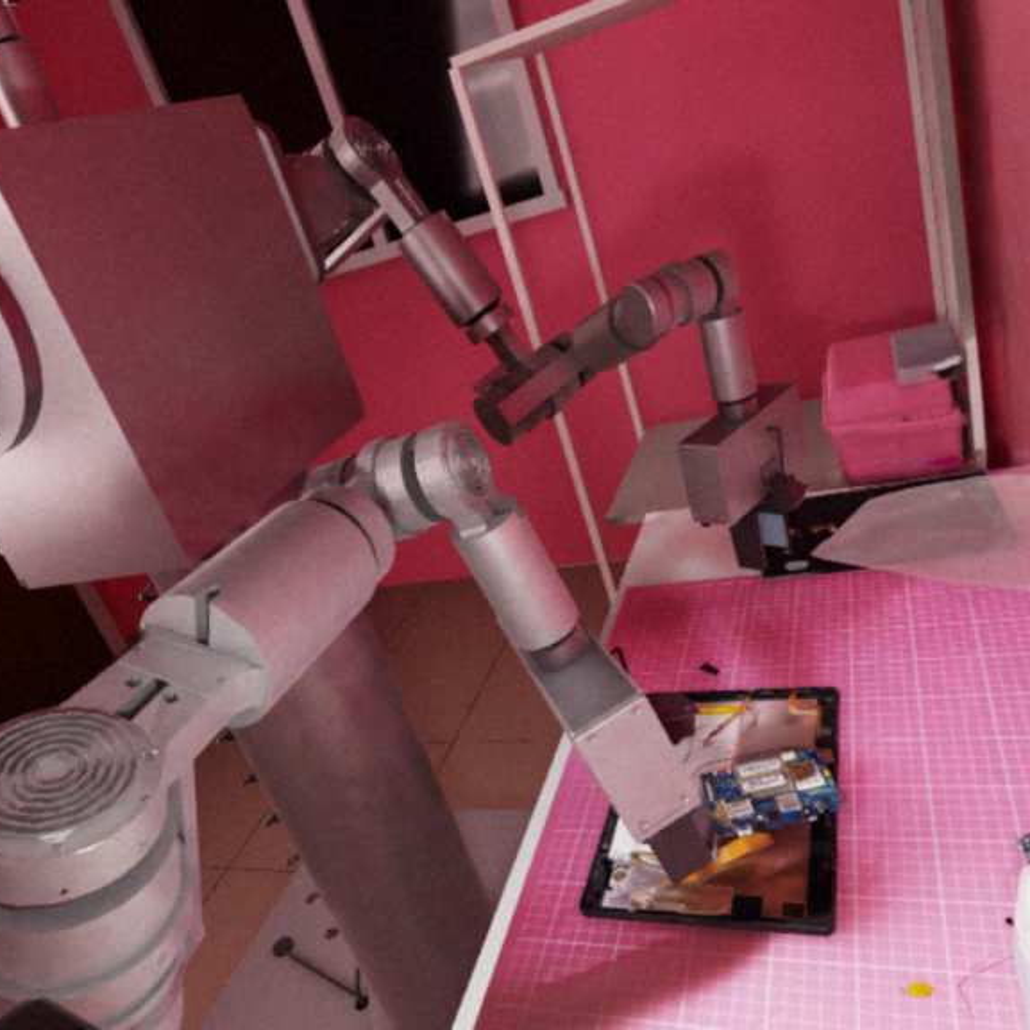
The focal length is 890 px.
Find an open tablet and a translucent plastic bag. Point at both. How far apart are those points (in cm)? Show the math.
Open tablet: at (757, 869), depth: about 61.3 cm
Translucent plastic bag: at (1014, 546), depth: about 80.6 cm
Gap across the image: about 36.4 cm
Depth gap = 80.6 - 61.3 = 19.3 cm
Straight-line distance = sqrt(gap across the image^2 + depth gap^2) = sqrt(36.4^2 + 19.3^2) = 41.2 cm
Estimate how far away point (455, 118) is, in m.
2.208
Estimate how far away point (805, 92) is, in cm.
194.6
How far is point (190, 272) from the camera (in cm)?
65.3
